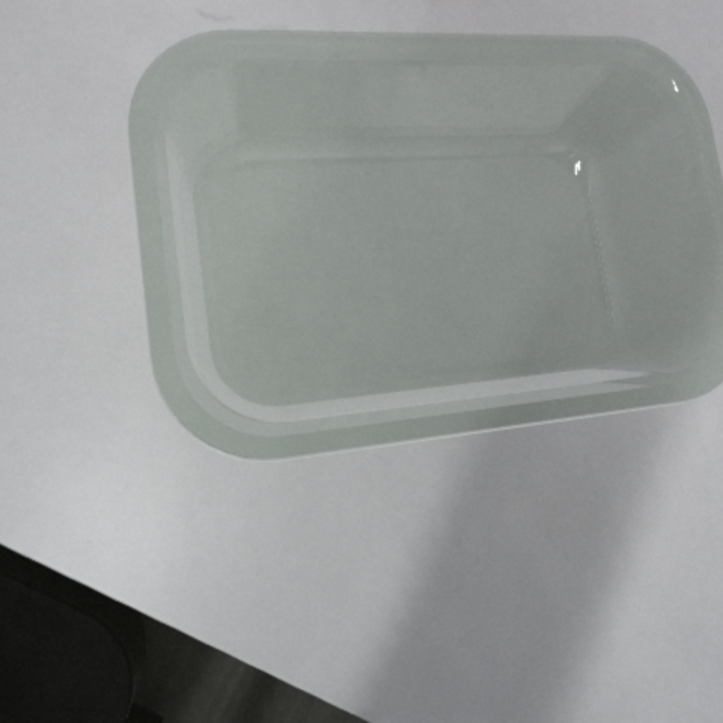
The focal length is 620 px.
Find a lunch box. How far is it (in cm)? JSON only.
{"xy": [464, 235], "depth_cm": 18.7}
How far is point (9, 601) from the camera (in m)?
0.641
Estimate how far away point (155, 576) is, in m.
0.161
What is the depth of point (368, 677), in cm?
16.9
